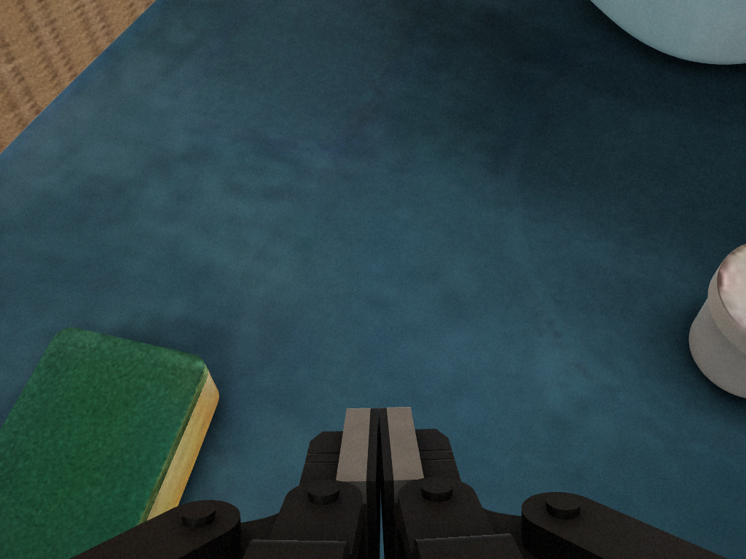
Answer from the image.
To line the tool tip up with the spot at (578,105), do you move up or down in the image? up
Along the approach vector, what's the offset from the TCP to the spot at (588,293)? about 19.9 cm
How much more must the gripper move forward for its fingers to be level with the spot at (77,455)? about 12.0 cm
What's the horizontal offset of the spot at (578,105) from the tool tip in this view? 11.5 cm to the right
Ignoring left-right and up-down, how far ahead of the fingers along the approach axis is the spot at (578,105)? about 28.8 cm
Tell me whether the spot at (588,293) is left or right of the end effector. right
